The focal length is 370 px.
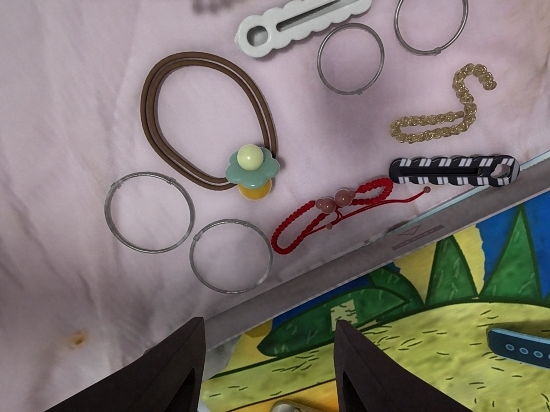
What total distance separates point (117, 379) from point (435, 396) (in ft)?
0.19

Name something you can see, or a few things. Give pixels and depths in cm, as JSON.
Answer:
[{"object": "gold chain", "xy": [437, 119], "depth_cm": 17.6}, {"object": "gray tray box", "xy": [289, 292], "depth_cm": 18.9}, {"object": "flower hair tie", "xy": [255, 184], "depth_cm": 16.2}, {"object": "silver hoop", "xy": [397, 31], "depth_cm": 16.3}, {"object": "black white hair clip", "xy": [418, 169], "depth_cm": 18.6}, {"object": "blue watch", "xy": [525, 349], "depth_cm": 19.8}]

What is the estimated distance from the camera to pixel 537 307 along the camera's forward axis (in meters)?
0.21

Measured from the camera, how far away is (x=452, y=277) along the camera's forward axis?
20.2cm

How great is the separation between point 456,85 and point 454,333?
13.8 cm

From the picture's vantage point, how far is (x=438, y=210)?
192mm

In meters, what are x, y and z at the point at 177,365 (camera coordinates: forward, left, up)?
(0.082, 0.022, -0.035)

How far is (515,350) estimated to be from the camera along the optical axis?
0.663 feet

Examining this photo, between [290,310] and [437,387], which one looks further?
[437,387]

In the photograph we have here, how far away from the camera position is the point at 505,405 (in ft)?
0.75

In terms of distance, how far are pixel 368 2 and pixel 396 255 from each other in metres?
0.11

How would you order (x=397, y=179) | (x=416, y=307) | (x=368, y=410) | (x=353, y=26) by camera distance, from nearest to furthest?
1. (x=368, y=410)
2. (x=353, y=26)
3. (x=397, y=179)
4. (x=416, y=307)

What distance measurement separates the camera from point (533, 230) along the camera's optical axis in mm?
193

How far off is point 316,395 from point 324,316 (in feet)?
0.19

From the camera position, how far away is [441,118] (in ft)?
0.58

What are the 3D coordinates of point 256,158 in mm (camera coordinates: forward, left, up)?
(161, 8, 21)

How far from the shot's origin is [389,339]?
214mm

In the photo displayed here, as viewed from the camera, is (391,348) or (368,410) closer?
(368,410)
